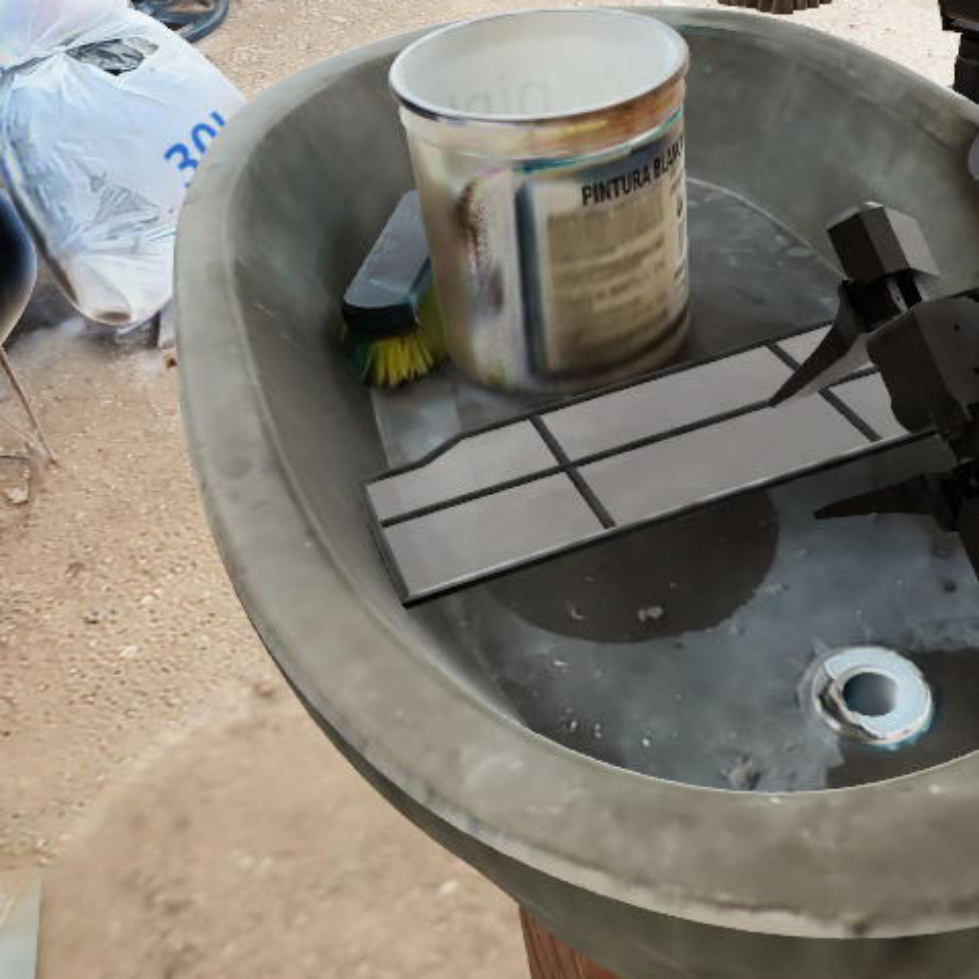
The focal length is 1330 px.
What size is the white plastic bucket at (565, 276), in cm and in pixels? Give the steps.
Physical size: about 25.3 cm
Edges: (538, 8), (538, 395)
Size in the image = 395 - 8 = 387 px
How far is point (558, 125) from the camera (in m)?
0.720
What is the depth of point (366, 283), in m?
0.855
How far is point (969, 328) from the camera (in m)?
0.569
